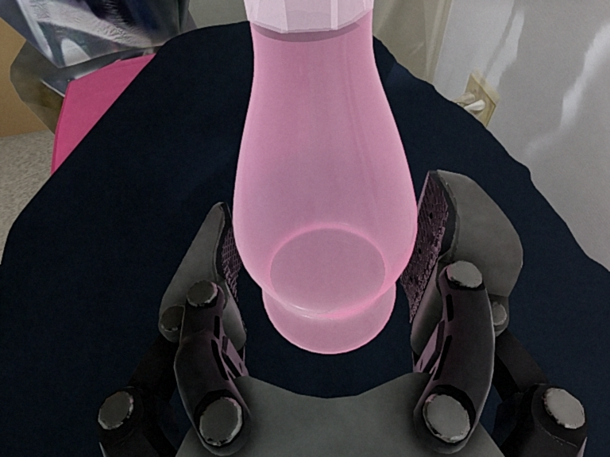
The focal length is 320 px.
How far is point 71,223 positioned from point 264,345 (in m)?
0.182

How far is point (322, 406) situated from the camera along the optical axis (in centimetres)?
6.7

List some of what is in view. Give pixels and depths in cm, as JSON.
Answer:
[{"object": "translucent pink bottle", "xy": [326, 94], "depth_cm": 6.3}]

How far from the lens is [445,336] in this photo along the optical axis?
71mm

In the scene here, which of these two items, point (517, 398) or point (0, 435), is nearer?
point (517, 398)

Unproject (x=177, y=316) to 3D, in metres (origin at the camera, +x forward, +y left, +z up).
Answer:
(0.090, 0.035, -0.024)

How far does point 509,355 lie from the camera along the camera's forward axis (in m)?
0.084

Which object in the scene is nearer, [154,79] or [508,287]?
[508,287]

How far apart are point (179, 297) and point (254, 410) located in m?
0.043

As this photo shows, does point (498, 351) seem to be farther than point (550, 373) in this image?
No

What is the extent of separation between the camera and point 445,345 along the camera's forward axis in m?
0.070

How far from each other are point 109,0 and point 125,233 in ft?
1.484

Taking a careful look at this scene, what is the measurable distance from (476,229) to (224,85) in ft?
1.059

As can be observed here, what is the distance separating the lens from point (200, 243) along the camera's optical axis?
0.109 meters

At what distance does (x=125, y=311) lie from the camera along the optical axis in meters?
0.201

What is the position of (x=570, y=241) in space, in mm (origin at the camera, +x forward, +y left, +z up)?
(202, -165, -8)

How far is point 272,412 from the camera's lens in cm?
6.7

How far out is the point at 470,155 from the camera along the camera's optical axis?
0.826 ft
